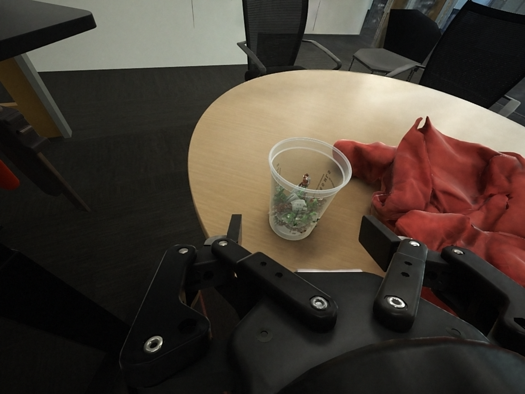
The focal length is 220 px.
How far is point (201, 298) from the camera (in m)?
0.931
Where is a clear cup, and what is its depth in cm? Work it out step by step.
Pixel: (297, 161)
Edges: (269, 220), (326, 142)
Apparent size = √((326 - 269)² + (220 - 142)²) = 97 px
Actual size ≈ 12.5 cm
Depth = focal length · actual size / apparent size = 220 · 12.5 / 97 = 28.4 cm
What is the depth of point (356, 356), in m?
0.040
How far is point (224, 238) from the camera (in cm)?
11.6
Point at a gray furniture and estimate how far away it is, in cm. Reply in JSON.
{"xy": [386, 59], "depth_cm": 161.8}
